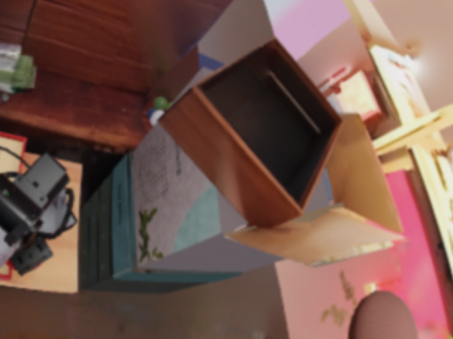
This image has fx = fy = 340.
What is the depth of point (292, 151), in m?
0.712
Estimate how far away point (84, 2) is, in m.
0.667
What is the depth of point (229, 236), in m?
0.521
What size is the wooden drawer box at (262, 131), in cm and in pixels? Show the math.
Physical size ≈ 24.8 cm
Endpoints: (211, 73), (314, 190)
Size in the image = √((314 - 211)² + (190 - 73)²) = 156 px
